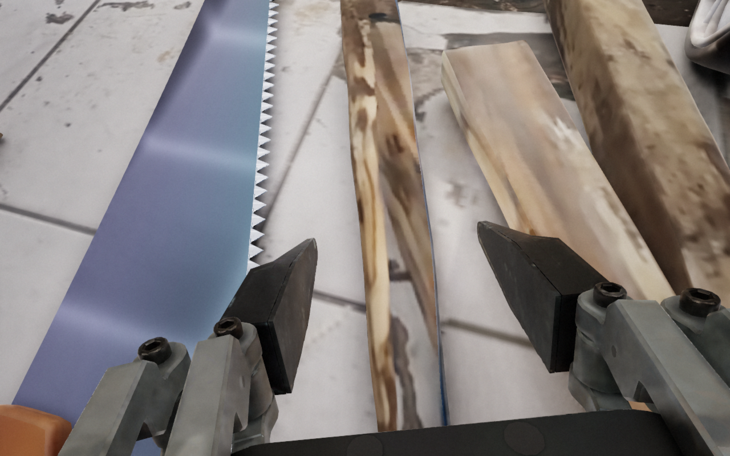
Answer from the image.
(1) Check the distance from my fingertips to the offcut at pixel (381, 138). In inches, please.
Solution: 2 inches
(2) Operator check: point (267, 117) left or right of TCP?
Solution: left
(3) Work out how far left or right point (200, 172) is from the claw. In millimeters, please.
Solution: 95 millimeters left
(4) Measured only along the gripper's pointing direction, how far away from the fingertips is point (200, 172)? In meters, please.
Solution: 0.06 meters
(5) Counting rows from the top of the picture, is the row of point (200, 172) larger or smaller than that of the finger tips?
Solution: smaller
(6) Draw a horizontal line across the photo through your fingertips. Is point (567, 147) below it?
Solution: no
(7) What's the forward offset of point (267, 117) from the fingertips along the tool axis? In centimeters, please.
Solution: 8 centimeters
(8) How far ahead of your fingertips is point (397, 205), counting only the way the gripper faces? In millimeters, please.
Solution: 12 millimeters
